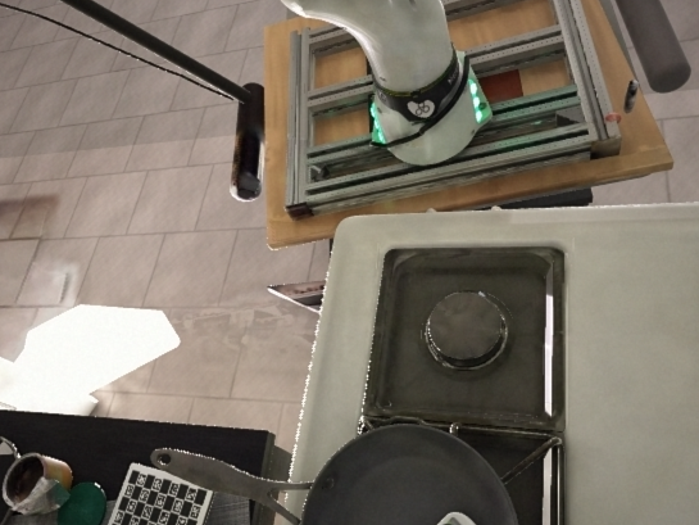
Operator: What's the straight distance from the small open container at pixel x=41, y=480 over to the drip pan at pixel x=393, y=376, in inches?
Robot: About 23.2 inches.
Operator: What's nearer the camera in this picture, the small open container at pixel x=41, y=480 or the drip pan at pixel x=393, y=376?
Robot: It's the drip pan.
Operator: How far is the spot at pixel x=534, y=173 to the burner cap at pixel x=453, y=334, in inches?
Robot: Roughly 13.4 inches.
